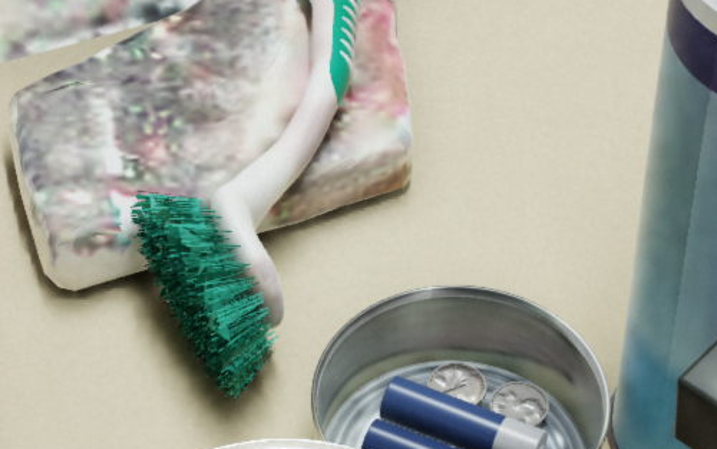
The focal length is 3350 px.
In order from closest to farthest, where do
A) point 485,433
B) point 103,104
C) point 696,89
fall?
point 696,89
point 485,433
point 103,104

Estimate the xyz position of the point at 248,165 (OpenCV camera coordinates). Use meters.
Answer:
(-0.034, -0.018, 1.046)

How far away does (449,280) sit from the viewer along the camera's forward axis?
1052 millimetres

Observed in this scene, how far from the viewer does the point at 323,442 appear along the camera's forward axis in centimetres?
92.0

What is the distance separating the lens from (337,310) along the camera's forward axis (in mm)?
1043

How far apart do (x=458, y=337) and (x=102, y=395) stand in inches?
4.31

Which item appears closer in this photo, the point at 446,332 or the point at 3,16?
the point at 446,332

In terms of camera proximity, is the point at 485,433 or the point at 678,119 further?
the point at 485,433

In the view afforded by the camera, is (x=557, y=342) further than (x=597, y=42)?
No

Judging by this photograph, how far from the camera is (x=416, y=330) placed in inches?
39.98

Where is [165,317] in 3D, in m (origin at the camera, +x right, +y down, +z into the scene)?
(-0.060, 0.029, 1.039)

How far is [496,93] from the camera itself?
1.107m

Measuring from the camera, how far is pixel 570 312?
3.428 ft

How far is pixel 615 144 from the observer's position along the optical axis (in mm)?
1093

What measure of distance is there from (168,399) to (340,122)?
110mm

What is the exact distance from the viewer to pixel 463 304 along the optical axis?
3.313 feet

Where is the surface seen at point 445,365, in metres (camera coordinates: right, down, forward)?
(0.026, 0.043, 1.022)

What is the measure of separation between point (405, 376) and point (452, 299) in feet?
0.103

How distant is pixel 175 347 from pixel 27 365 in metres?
0.046

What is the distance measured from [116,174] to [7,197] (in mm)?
47

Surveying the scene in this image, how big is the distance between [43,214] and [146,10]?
104 millimetres

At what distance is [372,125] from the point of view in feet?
3.488

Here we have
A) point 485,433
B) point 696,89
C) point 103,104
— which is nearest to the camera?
point 696,89
